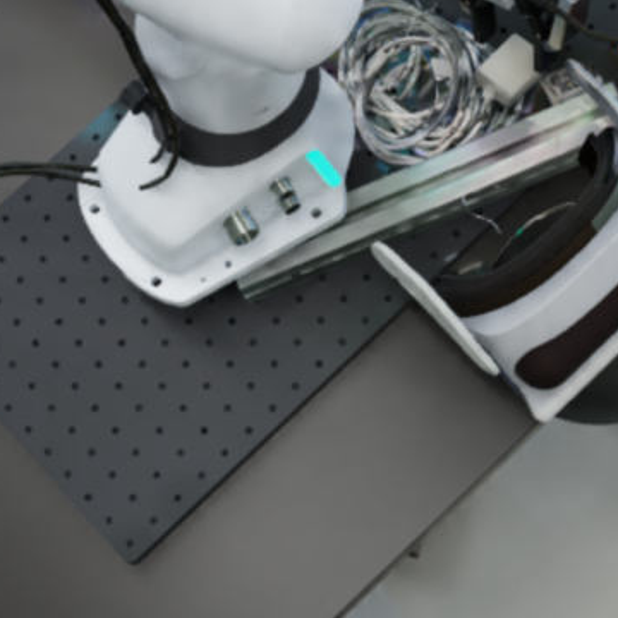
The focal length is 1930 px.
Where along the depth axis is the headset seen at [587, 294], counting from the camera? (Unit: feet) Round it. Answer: about 5 ft
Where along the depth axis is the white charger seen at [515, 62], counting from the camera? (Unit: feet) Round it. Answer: about 5 ft
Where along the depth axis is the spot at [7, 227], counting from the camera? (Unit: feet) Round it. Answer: about 5 ft
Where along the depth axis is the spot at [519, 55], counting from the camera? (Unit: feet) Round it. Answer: about 5 ft
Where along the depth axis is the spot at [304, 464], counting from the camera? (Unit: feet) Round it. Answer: about 5 ft
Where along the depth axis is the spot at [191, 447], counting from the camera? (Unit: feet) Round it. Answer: about 5 ft
